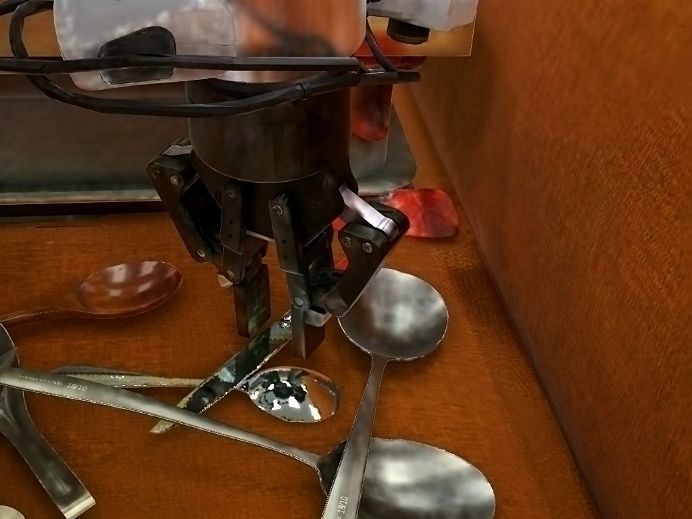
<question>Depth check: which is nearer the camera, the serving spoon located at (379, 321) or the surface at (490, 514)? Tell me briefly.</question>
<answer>The surface at (490, 514), by the look of it.</answer>
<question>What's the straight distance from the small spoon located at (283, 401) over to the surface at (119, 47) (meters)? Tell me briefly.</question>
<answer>The distance is about 0.203 meters.</answer>
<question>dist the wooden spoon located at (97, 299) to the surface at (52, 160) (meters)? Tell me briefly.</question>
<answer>Close to 0.109 meters.</answer>
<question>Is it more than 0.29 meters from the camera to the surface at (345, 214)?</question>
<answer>yep</answer>
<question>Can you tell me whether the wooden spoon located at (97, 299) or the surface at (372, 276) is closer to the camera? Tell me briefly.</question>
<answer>The surface at (372, 276) is nearer.</answer>
